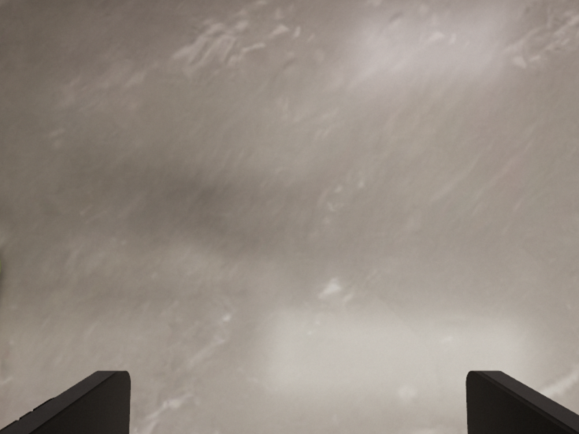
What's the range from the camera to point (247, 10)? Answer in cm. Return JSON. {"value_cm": 23.1}
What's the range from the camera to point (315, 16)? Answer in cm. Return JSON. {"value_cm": 23.2}
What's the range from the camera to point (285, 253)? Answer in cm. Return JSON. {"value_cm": 22.0}
